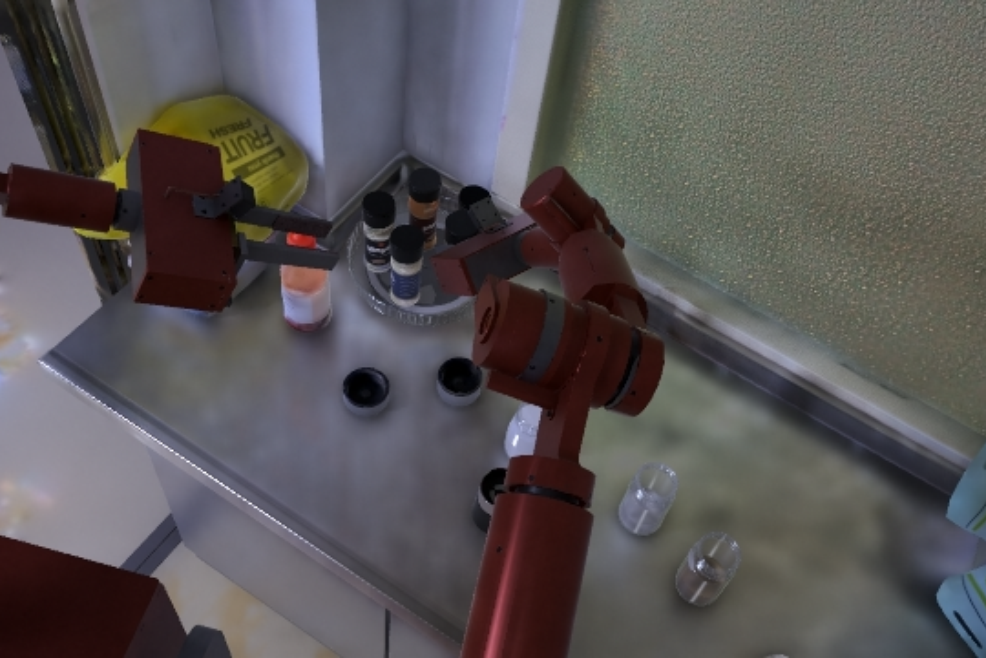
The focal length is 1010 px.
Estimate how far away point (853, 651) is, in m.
1.10
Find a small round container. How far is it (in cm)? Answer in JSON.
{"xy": [462, 382], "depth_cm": 121.9}
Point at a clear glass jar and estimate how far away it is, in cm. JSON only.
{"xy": [652, 476], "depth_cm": 112.9}
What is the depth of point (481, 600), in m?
0.62
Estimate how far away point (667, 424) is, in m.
1.23
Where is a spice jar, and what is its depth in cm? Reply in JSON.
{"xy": [411, 295], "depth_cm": 125.4}
